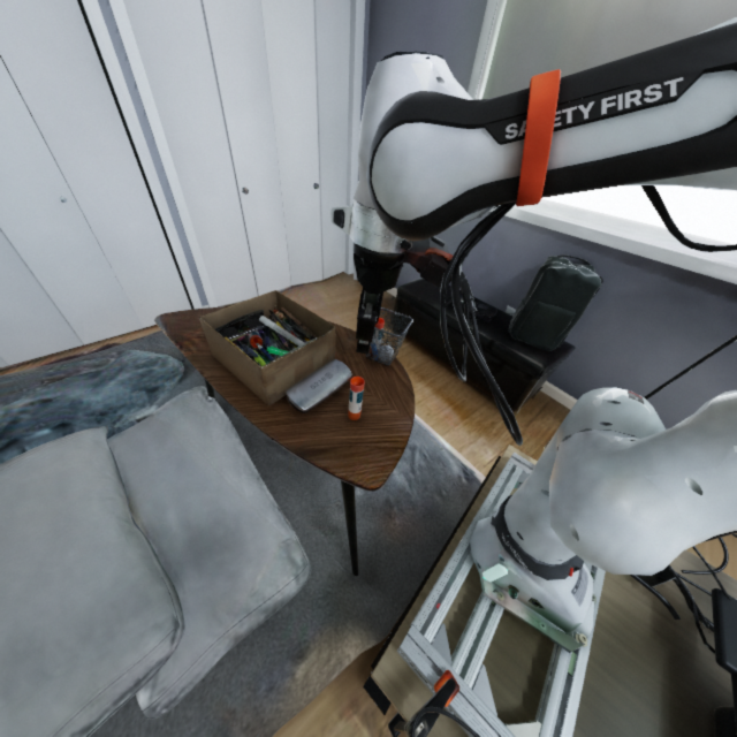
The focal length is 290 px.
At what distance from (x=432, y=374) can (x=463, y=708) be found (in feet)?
6.028

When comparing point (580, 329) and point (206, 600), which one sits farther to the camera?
point (580, 329)

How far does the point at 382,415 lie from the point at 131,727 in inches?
32.54

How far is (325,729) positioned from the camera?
34.88 inches

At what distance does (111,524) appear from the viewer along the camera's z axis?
0.606 metres

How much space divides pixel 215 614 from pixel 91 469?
1.536 feet

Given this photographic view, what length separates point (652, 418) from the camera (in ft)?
1.162

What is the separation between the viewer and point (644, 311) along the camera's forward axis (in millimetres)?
1523

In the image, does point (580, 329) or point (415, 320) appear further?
point (415, 320)

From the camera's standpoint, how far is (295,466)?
101.1cm

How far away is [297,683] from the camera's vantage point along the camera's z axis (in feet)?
2.103

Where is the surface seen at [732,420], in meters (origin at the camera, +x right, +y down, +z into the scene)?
(0.320, 0.046, 0.252)

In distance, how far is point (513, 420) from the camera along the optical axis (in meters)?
0.203

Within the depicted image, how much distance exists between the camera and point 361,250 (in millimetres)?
384

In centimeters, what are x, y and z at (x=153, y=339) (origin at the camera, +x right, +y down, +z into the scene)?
(-111.5, -15.2, 149.0)

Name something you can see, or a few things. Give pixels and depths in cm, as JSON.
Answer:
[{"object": "silver case", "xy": [326, 382], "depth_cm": 62.6}, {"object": "rucksack", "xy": [541, 304], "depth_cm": 160.3}, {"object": "cardboard box", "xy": [249, 372], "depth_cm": 58.0}]

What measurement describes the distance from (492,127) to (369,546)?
0.956 meters

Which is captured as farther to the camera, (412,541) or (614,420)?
(412,541)
